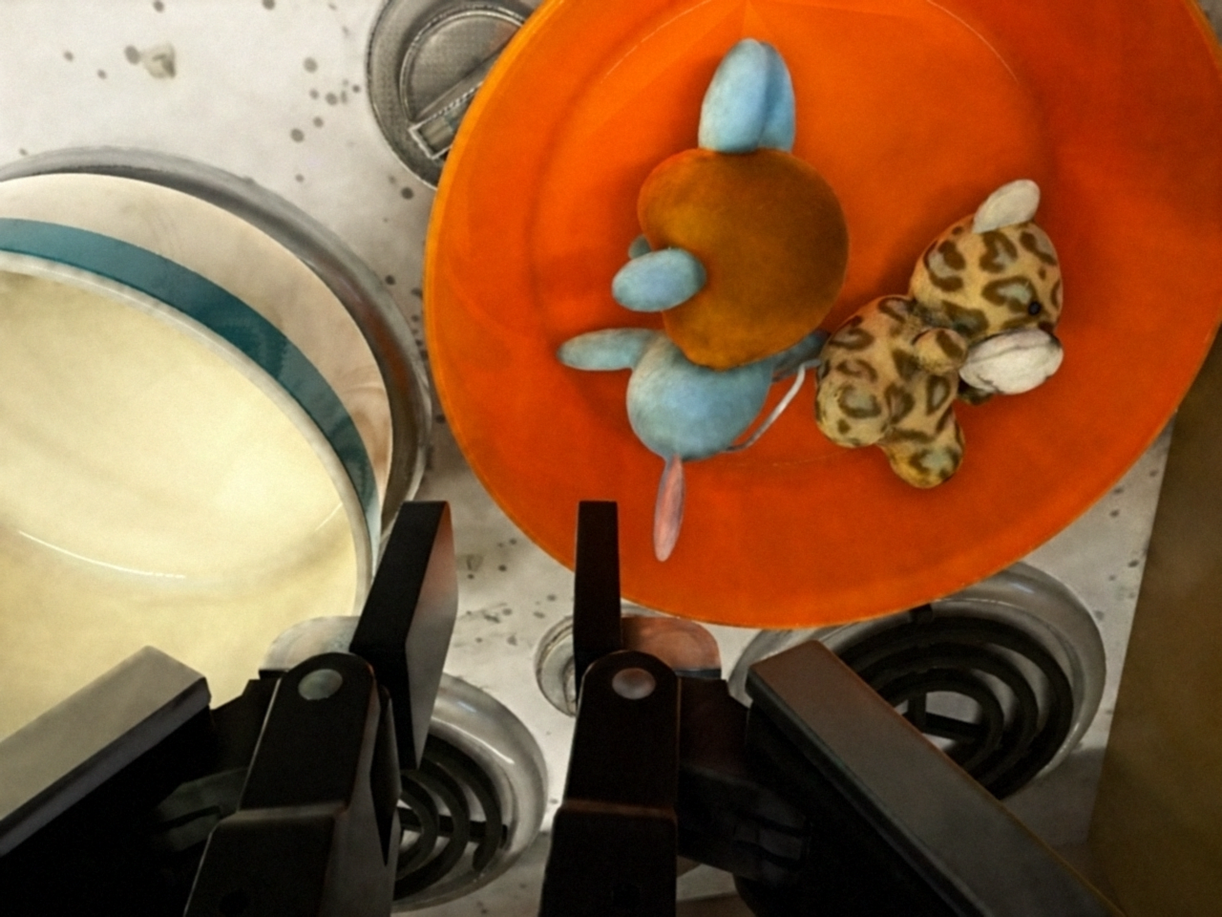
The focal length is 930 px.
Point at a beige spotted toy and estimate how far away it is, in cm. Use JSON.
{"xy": [1007, 281], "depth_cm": 19.1}
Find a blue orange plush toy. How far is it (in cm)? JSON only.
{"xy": [755, 289], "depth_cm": 17.5}
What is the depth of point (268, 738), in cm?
9.7
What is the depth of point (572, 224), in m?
0.212
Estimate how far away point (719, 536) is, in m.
0.237
